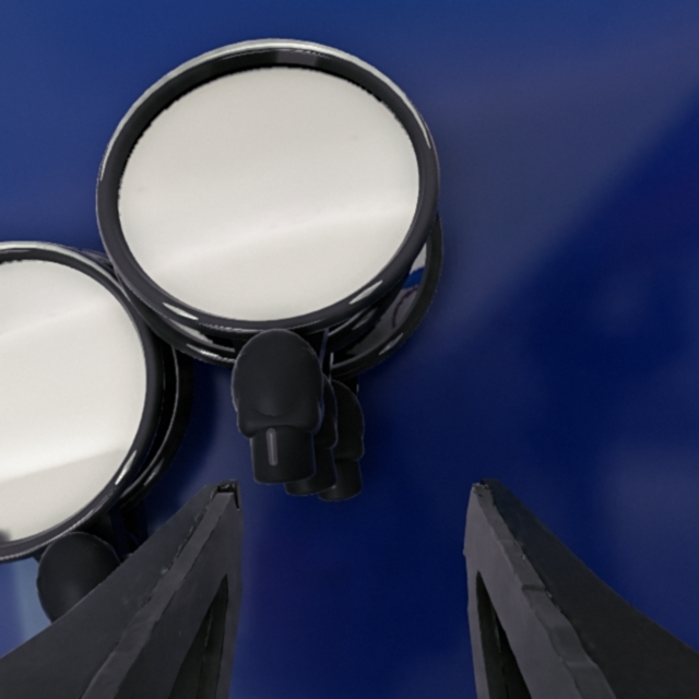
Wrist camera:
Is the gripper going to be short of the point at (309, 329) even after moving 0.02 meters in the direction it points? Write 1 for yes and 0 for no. 1
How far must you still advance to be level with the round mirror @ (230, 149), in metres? 0.079 meters along the approach axis.
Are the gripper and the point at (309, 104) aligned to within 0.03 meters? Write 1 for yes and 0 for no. 0
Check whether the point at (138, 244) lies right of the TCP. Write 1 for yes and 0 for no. 0
